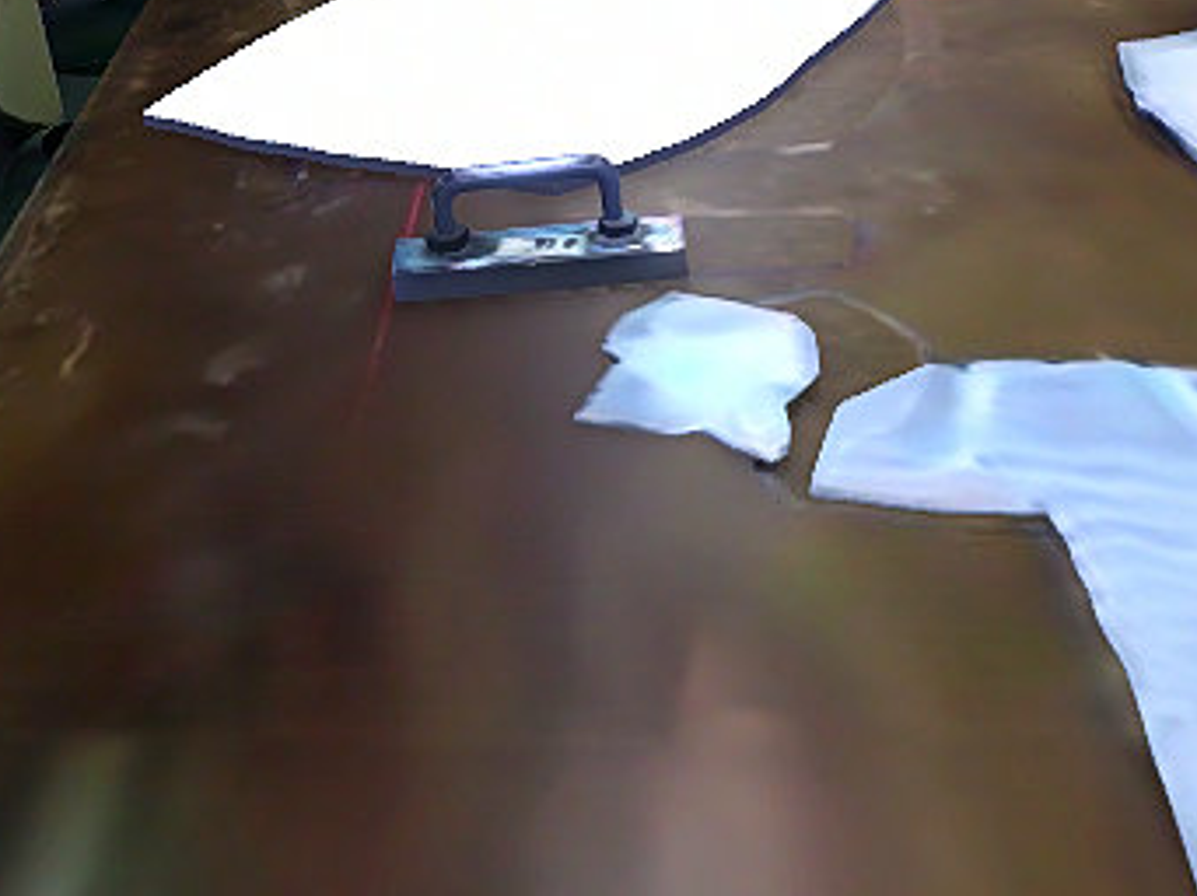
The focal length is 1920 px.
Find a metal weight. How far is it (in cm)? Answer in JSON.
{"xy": [425, 260], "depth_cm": 125.4}
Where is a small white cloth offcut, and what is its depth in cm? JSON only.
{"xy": [698, 351], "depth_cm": 114.9}
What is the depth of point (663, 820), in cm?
82.8
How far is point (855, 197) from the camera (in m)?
1.32
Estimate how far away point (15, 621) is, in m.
1.00
